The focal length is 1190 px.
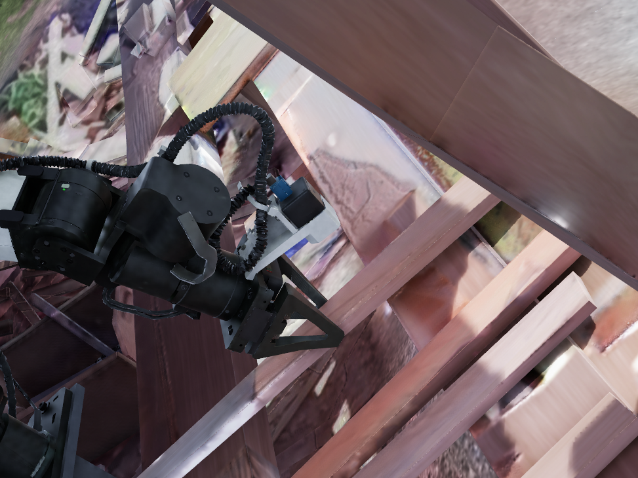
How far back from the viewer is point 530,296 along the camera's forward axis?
2.977 feet

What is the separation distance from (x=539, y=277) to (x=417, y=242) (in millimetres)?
156

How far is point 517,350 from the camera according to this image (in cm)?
87.2

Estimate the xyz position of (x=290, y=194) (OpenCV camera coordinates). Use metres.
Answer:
(-0.023, -0.037, 0.991)

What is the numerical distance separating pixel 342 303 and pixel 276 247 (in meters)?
0.10

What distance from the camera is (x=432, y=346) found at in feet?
3.12

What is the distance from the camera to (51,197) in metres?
0.96

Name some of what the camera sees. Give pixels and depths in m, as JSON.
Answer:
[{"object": "wooden slat", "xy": [595, 433], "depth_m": 0.768}]

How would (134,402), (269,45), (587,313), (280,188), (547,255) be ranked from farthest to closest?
(134,402) → (269,45) → (280,188) → (547,255) → (587,313)

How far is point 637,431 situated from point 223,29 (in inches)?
45.97

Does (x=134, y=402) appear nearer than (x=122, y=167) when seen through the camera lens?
No

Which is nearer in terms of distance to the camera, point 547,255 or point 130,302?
point 547,255

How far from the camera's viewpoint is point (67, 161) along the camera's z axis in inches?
39.35

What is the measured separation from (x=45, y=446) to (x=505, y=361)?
593 mm

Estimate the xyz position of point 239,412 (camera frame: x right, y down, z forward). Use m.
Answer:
(-0.071, 0.156, 1.068)

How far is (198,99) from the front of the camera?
168.2 cm

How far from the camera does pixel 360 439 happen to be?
0.95m

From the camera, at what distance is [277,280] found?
3.292 ft
